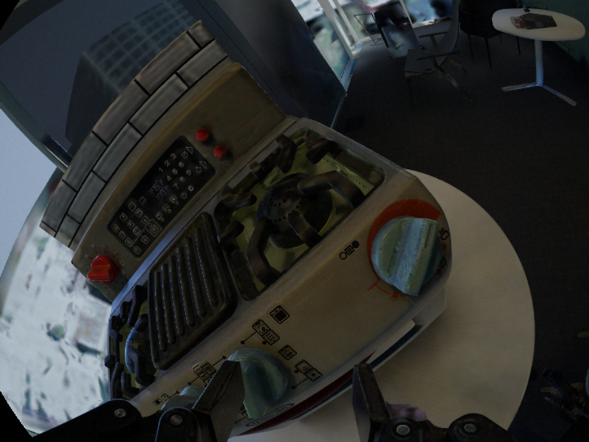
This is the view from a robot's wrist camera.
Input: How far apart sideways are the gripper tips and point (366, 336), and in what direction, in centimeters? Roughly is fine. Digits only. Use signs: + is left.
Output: -4
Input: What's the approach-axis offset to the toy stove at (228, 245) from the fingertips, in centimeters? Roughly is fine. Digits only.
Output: 9
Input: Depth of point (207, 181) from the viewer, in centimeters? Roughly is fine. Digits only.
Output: 26
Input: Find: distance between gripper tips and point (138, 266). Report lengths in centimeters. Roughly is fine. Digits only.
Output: 28
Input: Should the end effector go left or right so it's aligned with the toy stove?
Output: left
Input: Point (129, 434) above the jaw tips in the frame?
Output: no
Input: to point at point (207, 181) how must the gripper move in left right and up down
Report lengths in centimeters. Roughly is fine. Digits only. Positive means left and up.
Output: [11, 11]
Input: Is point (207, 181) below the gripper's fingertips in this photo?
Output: no
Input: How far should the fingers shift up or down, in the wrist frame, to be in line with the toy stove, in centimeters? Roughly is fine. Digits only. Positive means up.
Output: 5
